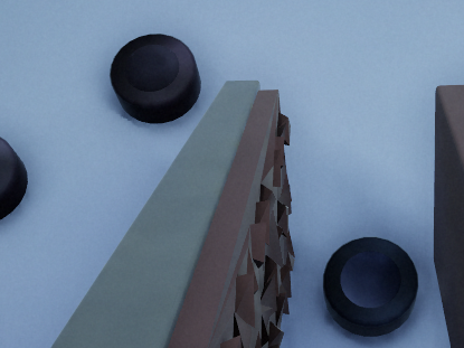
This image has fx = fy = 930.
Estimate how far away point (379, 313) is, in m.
0.10
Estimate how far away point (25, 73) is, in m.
0.12
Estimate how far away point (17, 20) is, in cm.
12.5
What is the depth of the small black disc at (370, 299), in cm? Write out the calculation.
True size: about 1.1 cm
Edge pixels: (370, 236), (370, 336)
Size in the image = 336 - 236 = 100 px
Distance = focal length * true size / size in the image = 930 * 1.1 / 100 = 10.2 cm
